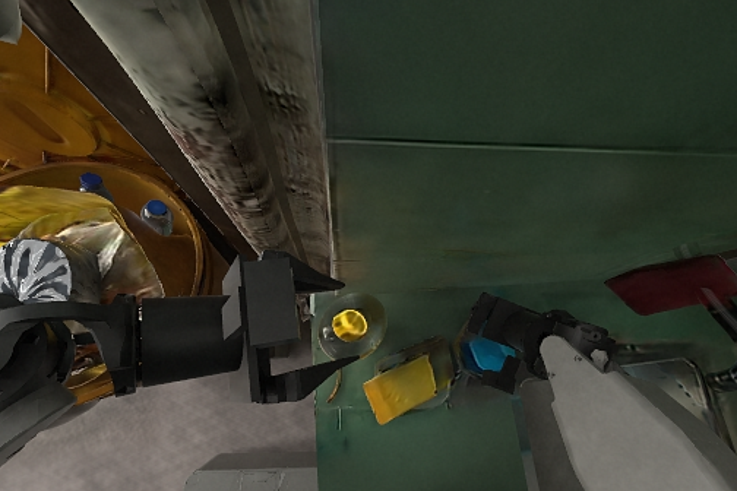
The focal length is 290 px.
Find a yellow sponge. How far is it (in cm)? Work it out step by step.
Pixel: (397, 389)
Edges: (370, 405), (432, 372)
Apparent span = sqrt((432 - 370)**2 + (405 - 372)**2) = 70 px
Actual span ~ 11.7 cm
Depth = focal length * actual span / apparent span = 290 * 11.7 / 70 = 48.5 cm
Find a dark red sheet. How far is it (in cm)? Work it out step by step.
Pixel: (683, 281)
Edges: (670, 261), (679, 308)
Apparent span = sqrt((679 - 670)**2 + (308 - 261)**2) = 48 px
Actual span ~ 6.5 cm
Depth = focal length * actual span / apparent span = 290 * 6.5 / 48 = 39.3 cm
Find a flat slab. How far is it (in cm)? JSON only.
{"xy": [443, 389], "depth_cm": 51.0}
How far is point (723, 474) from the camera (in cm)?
19.0
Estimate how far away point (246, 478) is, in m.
1.029
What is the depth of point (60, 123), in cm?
47.1
